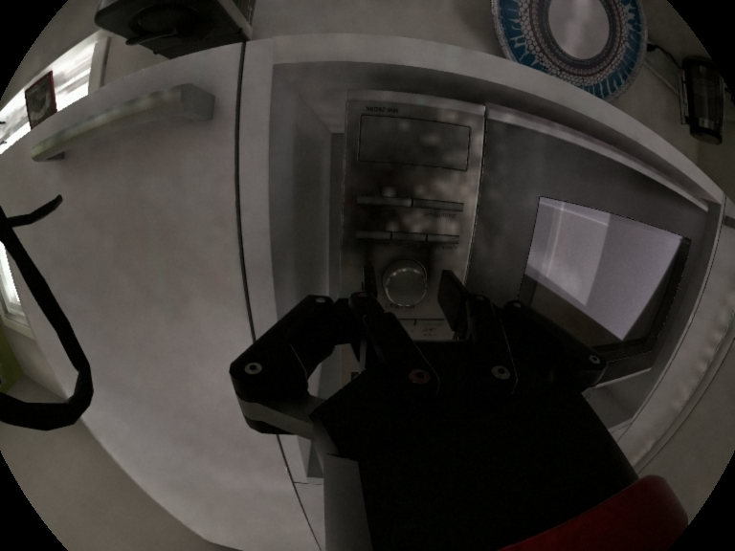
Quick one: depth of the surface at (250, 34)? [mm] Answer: 336 mm
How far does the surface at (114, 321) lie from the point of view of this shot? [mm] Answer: 177 mm
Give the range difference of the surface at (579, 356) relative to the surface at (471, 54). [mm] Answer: -36 mm
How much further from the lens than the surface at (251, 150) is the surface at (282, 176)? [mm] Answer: 36 mm
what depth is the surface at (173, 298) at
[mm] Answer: 170 mm
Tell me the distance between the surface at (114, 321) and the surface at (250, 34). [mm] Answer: 494 mm
